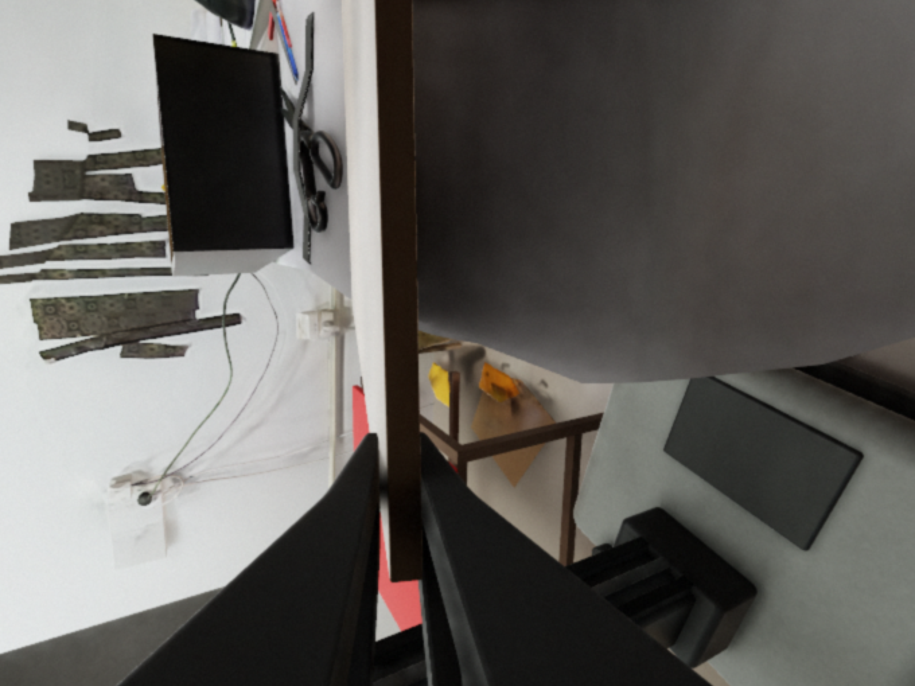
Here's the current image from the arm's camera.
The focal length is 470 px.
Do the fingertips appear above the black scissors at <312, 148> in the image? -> no
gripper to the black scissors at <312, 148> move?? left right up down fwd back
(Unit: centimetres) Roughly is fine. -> left 8, up 3, forward 44
